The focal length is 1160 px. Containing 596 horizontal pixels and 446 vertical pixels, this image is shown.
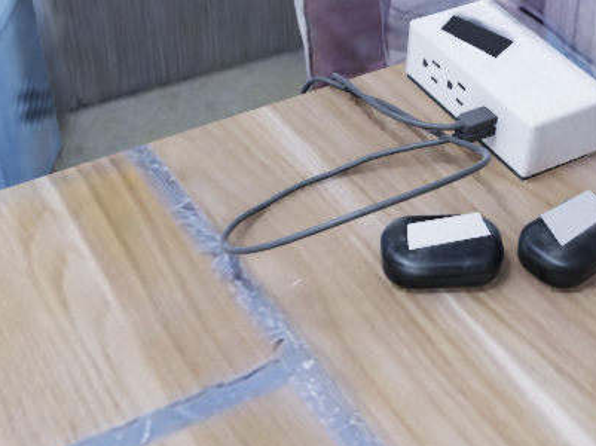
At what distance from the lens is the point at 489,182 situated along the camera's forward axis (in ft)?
2.45

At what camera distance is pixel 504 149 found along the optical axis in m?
0.75

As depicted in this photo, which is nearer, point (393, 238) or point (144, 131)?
point (393, 238)

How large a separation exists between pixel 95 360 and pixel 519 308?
24.0cm

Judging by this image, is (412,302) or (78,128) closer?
(412,302)

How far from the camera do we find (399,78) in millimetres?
833

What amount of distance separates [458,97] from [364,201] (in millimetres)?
108

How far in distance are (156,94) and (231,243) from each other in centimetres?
158.1

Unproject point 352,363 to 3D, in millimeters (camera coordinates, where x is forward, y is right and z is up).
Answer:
(631, 30, -77)

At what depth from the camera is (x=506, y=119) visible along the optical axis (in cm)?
73.6

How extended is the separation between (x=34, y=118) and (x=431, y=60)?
4.198ft

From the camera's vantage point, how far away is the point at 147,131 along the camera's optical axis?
215.8 centimetres

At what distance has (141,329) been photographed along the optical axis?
2.137 feet

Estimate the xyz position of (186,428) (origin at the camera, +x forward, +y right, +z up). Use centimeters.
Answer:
(59.9, -5.7, -10.6)

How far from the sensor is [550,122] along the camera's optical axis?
719 mm

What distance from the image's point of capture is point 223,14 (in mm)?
2241

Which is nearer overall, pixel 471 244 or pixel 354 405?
pixel 354 405
